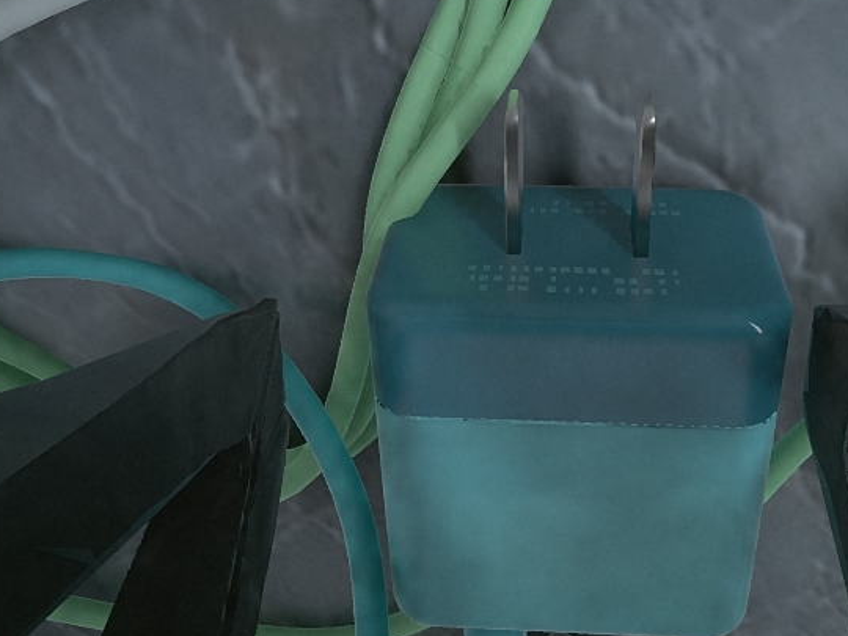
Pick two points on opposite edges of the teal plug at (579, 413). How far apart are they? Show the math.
Real size ≈ 4.9 cm
Opposite edges: (579, 186), (579, 632)
Size in the image = 632 - 186 = 446 px
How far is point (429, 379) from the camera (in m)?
0.094
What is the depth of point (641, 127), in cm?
9.1
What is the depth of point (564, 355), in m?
0.092
